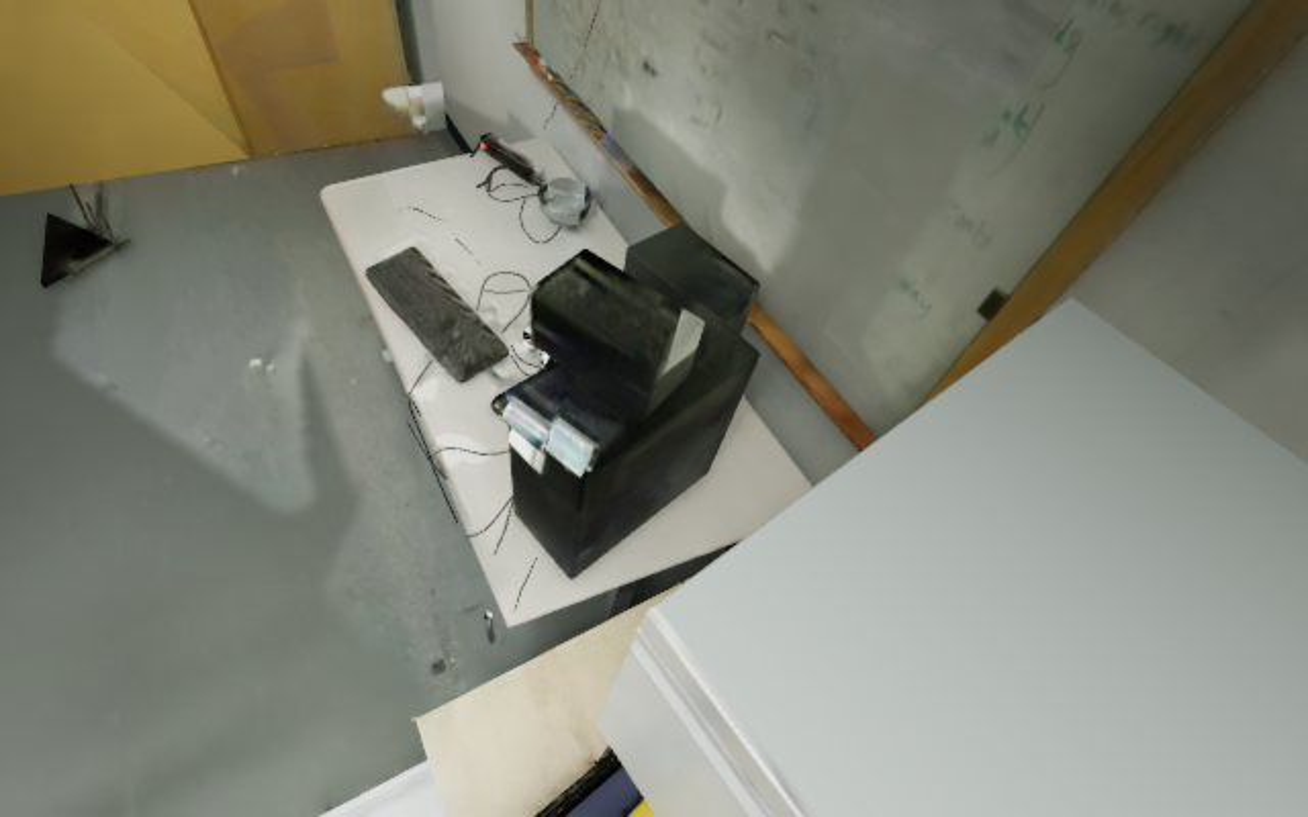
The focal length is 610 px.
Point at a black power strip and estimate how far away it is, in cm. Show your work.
Pixel: (524, 172)
Opposite edges: (480, 138), (545, 181)
Apparent size = √((545 − 480)² + (181 − 138)²) = 78 px
Physical size ≈ 24.9 cm
Depth = focal length × physical size ÷ apparent size = 610 × 24.9 ÷ 78 = 194.7 cm
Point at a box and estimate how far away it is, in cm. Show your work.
Pixel: (599, 344)
Opposite edges: (540, 279), (684, 377)
Apparent size = √((684 − 540)² + (377 − 279)²) = 174 px
Physical size ≈ 26.2 cm
Depth = focal length × physical size ÷ apparent size = 610 × 26.2 ÷ 174 = 91.9 cm
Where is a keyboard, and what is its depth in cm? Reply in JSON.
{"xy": [413, 295], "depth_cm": 155.3}
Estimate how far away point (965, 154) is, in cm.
89.3
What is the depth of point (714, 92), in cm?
131.7
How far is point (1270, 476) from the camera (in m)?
0.443
